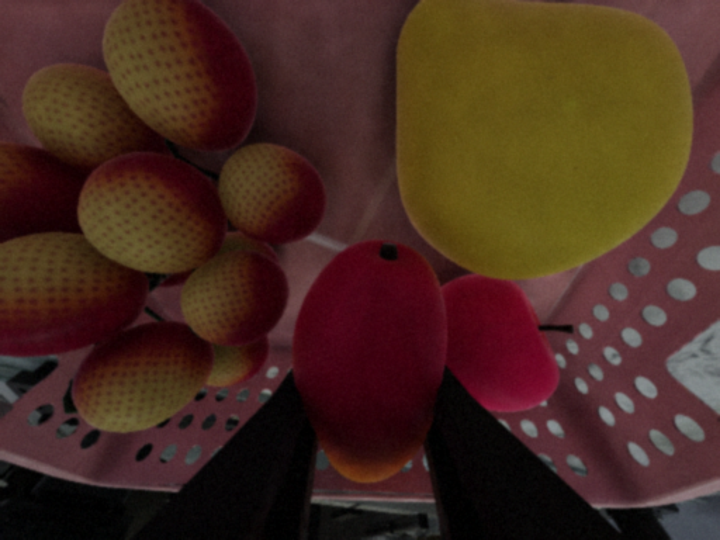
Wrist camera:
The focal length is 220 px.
1. Please tell me whether the red mango @ (374, 319) or point (308, 466) is farther from the camera.
Point (308, 466).
2. In this picture, how far from the camera is point (542, 446)?
Roughly 12.1cm.
3. What margin of depth does point (605, 425) have over the yellow pear @ (553, 110)?
Roughly 7.7cm.
4. What's nearer the camera in this picture, point (701, 416) or point (153, 303)?
Point (701, 416).
5. Judge whether point (243, 82) lies more than 3.9cm away from the camera. True or false?
True.
6. I want to know how far point (393, 367) is from the camera.
Roughly 5.0cm.
